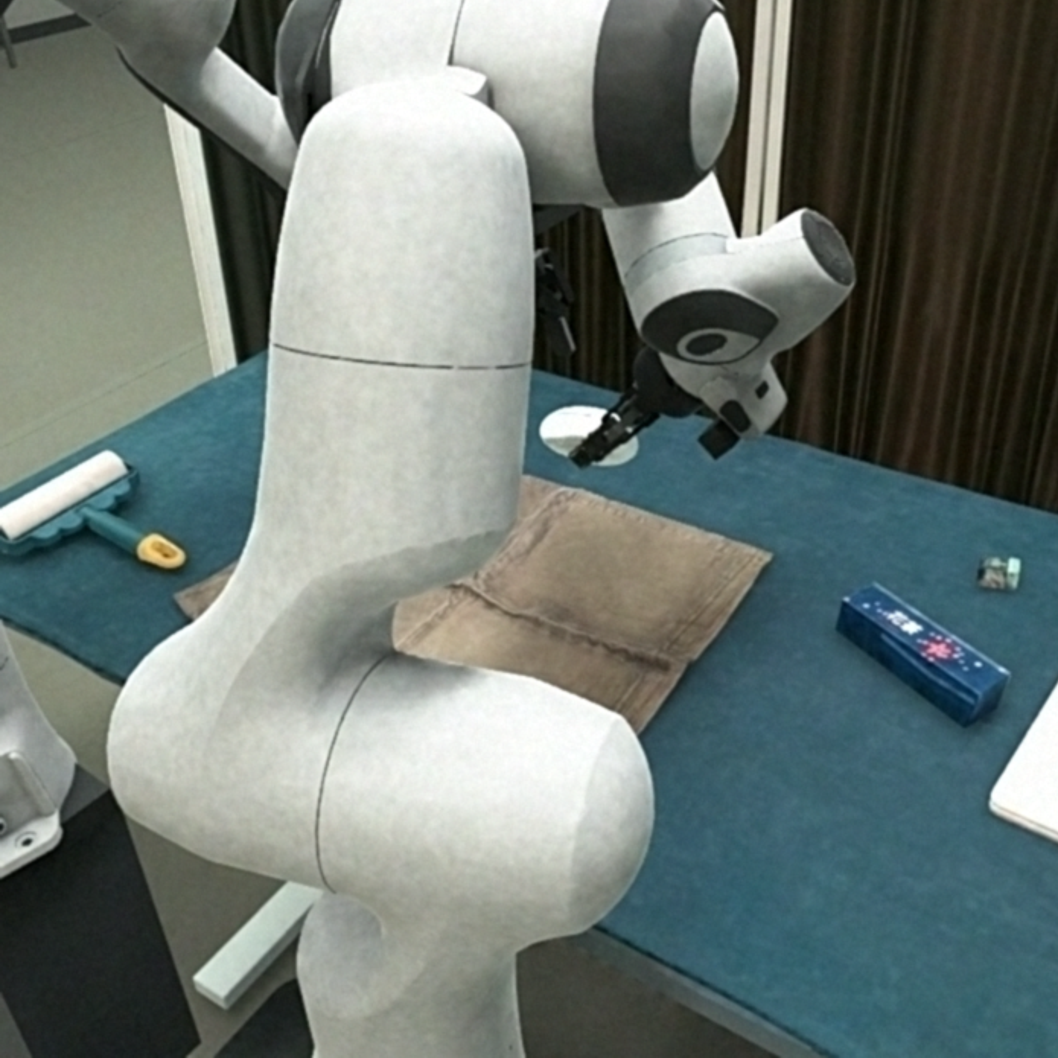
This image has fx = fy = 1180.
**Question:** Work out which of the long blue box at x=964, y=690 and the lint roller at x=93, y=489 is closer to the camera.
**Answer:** the long blue box

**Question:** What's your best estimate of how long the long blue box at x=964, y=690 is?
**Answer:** roughly 16.8cm

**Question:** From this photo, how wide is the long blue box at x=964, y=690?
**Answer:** roughly 6.1cm

